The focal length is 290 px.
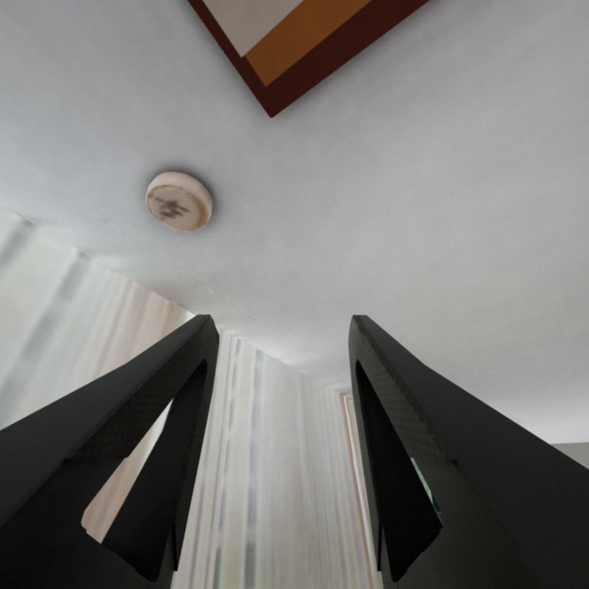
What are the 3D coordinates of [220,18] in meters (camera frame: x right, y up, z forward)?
(-0.017, 0.062, 0.066)

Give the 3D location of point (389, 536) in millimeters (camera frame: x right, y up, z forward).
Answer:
(22, -56, 67)

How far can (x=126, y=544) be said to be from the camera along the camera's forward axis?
0.219 feet

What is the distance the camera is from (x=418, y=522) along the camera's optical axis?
0.223ft

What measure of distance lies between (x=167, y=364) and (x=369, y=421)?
0.05 m

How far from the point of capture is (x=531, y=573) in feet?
0.09

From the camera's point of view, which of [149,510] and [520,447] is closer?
[520,447]

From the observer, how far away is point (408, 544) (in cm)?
6.6

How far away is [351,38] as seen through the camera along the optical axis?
2.66 inches

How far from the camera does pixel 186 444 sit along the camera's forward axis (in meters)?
0.08

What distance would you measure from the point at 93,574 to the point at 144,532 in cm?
2.8

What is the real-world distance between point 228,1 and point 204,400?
0.322 feet

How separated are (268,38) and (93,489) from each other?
0.312 ft

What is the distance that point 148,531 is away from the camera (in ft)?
0.22

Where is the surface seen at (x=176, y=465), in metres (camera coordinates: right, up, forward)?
(-0.030, -0.044, 0.075)

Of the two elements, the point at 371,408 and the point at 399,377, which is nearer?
the point at 399,377

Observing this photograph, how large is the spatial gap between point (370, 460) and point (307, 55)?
10.2cm

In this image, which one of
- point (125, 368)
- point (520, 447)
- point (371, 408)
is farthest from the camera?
point (371, 408)

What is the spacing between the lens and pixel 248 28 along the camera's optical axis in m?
0.07

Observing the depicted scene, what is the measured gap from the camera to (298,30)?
0.07m

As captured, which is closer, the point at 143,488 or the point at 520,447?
the point at 520,447

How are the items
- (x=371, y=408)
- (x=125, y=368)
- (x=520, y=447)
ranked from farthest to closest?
(x=371, y=408) → (x=125, y=368) → (x=520, y=447)
